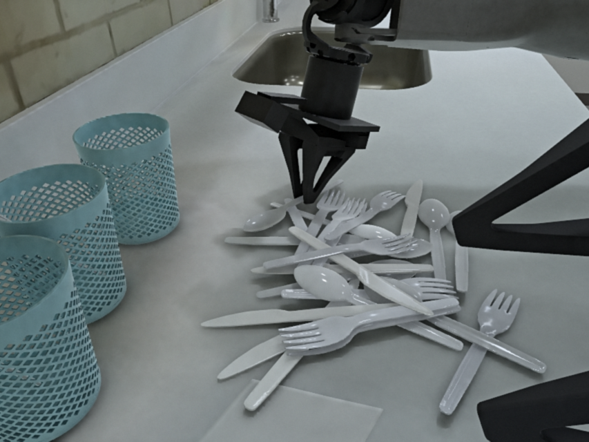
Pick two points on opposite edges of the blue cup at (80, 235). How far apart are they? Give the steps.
Real size ~ 12.5 cm
Endpoints: (15, 174), (125, 278)
Size in the image = sqrt((125 - 15)**2 + (278 - 174)**2) = 151 px
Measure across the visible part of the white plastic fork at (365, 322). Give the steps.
Real size ~ 11.0 cm
Endpoints: (283, 342), (414, 311)
Size in the image = sqrt((414 - 283)**2 + (342 - 311)**2) = 135 px
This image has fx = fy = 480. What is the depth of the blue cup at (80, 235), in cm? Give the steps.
Depth = focal length * real size / size in the image = 480 * 12.5 / 151 = 39.7 cm
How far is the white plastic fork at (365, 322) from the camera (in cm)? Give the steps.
Depth = focal length * real size / size in the image = 480 * 11.0 / 135 = 39.1 cm
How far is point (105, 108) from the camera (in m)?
0.677
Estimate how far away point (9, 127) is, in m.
0.506
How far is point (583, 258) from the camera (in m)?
0.459
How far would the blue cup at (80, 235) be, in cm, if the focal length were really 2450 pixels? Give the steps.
Depth = focal length * real size / size in the image = 2450 * 12.5 / 151 = 202.8 cm
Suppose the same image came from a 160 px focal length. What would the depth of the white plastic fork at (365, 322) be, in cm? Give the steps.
Depth = focal length * real size / size in the image = 160 * 11.0 / 135 = 13.0 cm
